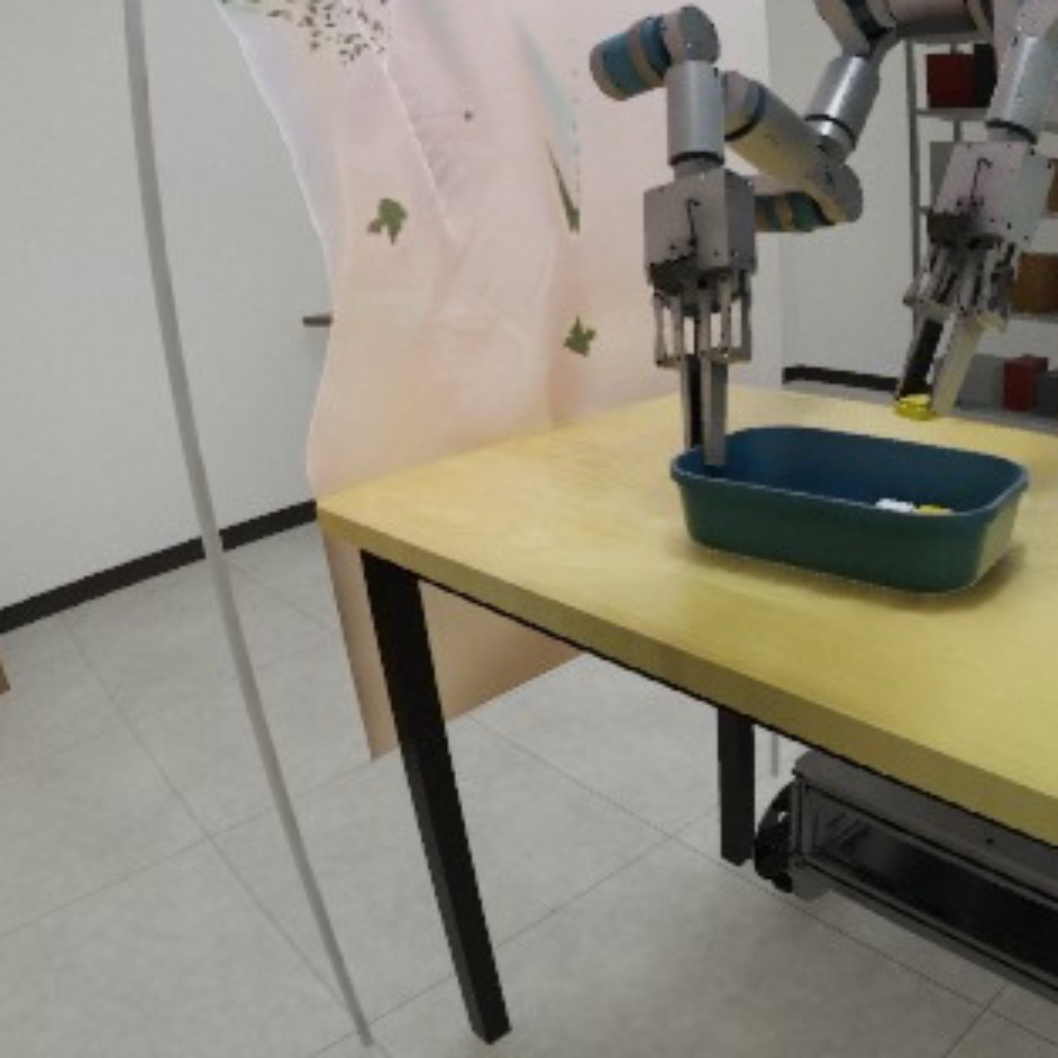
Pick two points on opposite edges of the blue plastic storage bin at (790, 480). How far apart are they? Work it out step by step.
True size ≈ 23.4 cm
Edge pixels: (674, 480), (1013, 532)
Size in the image = √((1013 − 674)² + (532 − 480)²) = 343 px
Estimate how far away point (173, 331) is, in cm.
75.9
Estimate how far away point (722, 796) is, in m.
1.429
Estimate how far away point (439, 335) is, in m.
0.908
